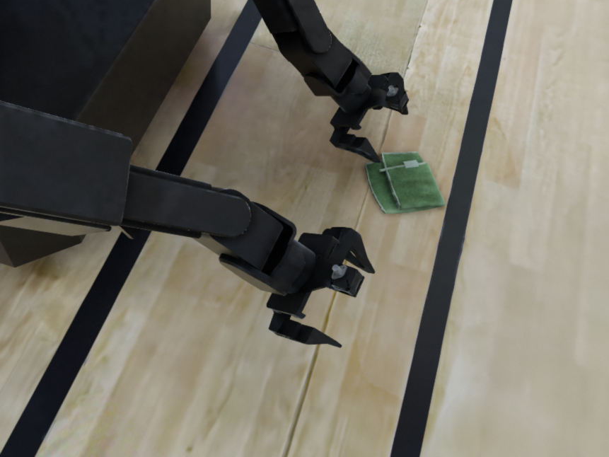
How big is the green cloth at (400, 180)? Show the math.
True span ~ 11.2 cm
Opposite edges: (369, 188), (432, 174)
Apparent span = sqrt((432 - 369)**2 + (188 - 174)**2) = 65 px
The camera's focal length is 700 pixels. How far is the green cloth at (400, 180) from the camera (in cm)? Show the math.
Depth = focal length * true span / apparent span = 700 * 11.2 / 65 = 120.6 cm
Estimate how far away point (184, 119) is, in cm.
116.5
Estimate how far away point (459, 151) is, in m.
1.224
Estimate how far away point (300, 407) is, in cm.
93.5
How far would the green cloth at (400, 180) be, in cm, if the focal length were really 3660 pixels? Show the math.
Depth = focal length * true span / apparent span = 3660 * 11.2 / 65 = 630.6 cm
